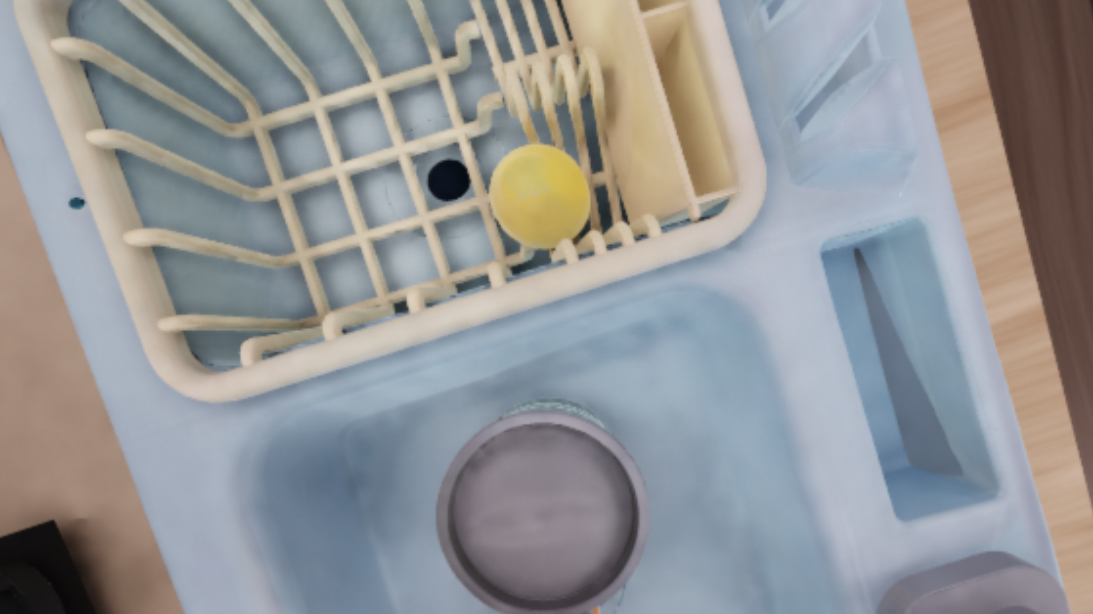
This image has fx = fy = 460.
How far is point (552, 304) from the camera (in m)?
0.139
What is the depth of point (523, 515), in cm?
14.5
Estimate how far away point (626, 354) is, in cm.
19.3
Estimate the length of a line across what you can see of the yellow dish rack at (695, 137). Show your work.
Physical size ~ 18.9 cm
Edge pixels: (84, 194), (764, 194)
Size in the image = 764 - 84 = 680 px
